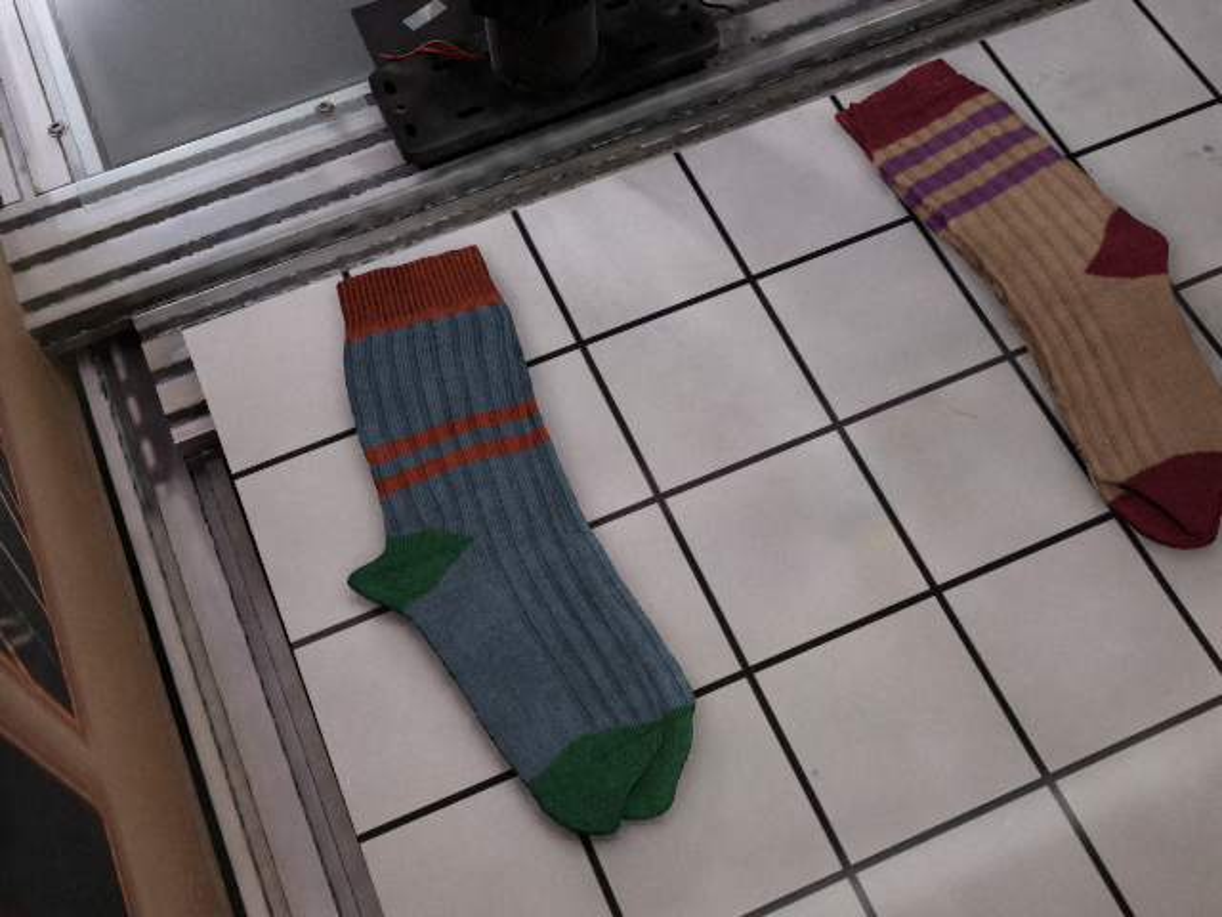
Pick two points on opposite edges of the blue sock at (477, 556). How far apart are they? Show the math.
Actual span ~ 10.0 cm
Edges: (366, 599), (563, 523)
Span in pixels = sqrt((563 - 366)**2 + (599 - 523)**2) = 211 px
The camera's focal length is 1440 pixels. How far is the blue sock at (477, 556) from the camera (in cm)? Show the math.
Depth = focal length * actual span / span in pixels = 1440 * 10.0 / 211 = 68.2 cm
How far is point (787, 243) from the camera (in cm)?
78.8
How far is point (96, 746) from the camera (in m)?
0.575
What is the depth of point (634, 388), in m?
0.747
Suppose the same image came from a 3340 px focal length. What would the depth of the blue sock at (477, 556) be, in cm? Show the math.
Depth = focal length * actual span / span in pixels = 3340 * 10.0 / 211 = 158.3 cm
